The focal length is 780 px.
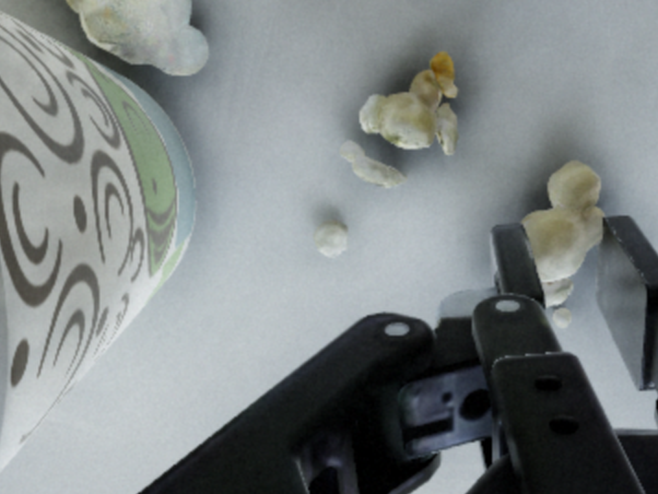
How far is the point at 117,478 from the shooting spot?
0.194m

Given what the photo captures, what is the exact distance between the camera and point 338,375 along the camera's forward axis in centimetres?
11.1

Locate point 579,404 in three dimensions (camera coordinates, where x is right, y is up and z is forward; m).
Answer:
(0.030, -0.019, 0.090)

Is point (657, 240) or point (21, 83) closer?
point (21, 83)

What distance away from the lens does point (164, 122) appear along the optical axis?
170 millimetres

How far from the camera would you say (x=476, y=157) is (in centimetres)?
17.3

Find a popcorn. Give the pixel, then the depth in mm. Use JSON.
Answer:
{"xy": [566, 251], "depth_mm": 158}

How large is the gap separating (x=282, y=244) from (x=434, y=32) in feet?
0.190

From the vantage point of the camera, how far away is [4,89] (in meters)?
0.089

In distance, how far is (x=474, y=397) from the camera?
12.2 cm

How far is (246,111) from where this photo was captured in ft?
0.582

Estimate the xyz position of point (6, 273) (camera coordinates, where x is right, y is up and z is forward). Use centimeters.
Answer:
(-2.9, -0.3, 7.6)

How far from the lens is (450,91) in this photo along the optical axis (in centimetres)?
15.9

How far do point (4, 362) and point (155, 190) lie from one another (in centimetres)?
7.4

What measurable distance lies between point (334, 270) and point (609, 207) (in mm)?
64
